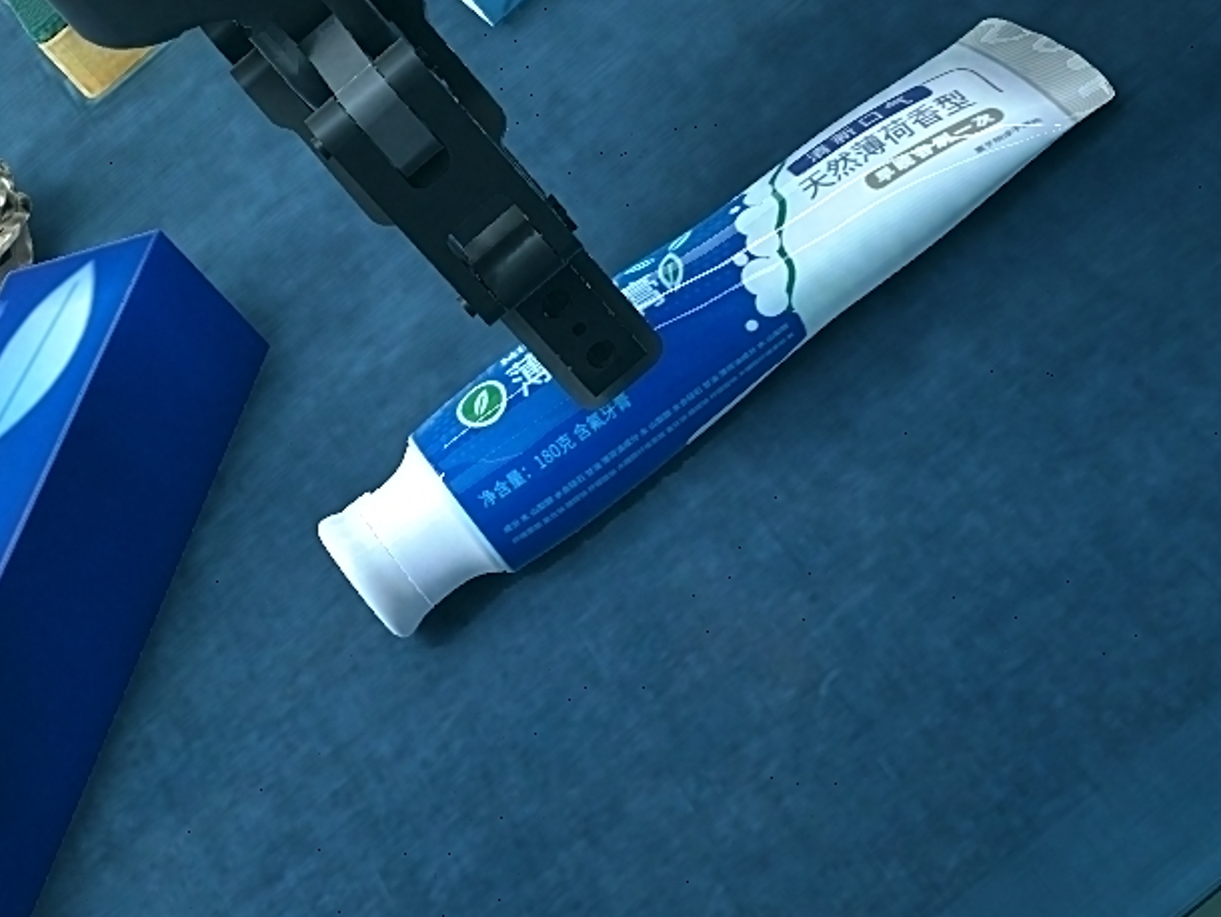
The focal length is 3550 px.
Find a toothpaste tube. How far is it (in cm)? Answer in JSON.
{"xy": [523, 455], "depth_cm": 76.6}
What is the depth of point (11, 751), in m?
0.818
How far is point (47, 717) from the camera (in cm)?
82.9
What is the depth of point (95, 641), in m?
0.846
